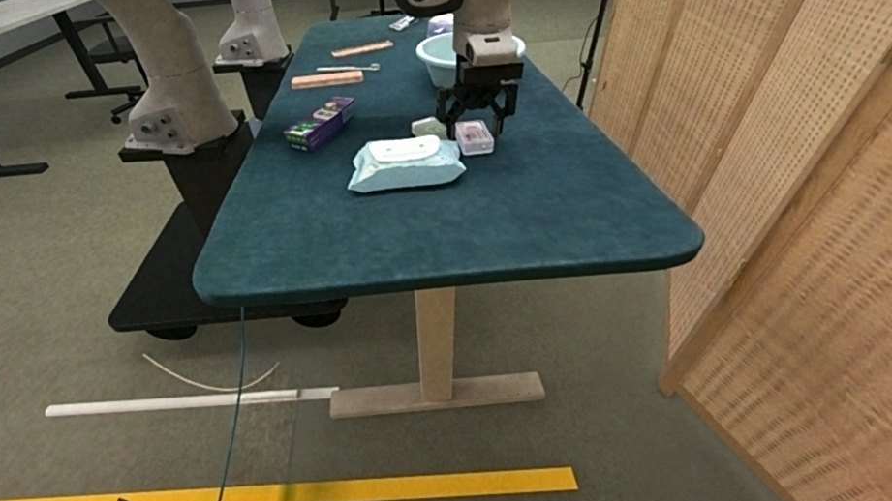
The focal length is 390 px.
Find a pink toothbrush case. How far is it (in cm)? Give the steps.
Location: (335, 77)
Edge pixels: (291, 83), (363, 75)
Size in pixels = √((363 − 291)² + (83 − 75)²) = 72 px
Physical size ≈ 19.0 cm
Distance from the camera = focal length × physical size / size in pixels = 390 × 19.0 / 72 = 102.9 cm
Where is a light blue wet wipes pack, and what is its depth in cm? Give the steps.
Location: (400, 157)
Edge pixels: (356, 168), (458, 156)
Size in pixels = √((458 − 356)² + (168 − 156)²) = 103 px
Physical size ≈ 17.5 cm
Distance from the camera = focal length × physical size / size in pixels = 390 × 17.5 / 103 = 66.3 cm
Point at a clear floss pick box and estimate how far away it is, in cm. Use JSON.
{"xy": [468, 134], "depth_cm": 72.3}
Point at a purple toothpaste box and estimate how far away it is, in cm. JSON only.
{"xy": [306, 130], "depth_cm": 75.2}
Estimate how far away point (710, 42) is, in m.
1.185
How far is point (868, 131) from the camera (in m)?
0.557
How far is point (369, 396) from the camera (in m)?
1.096
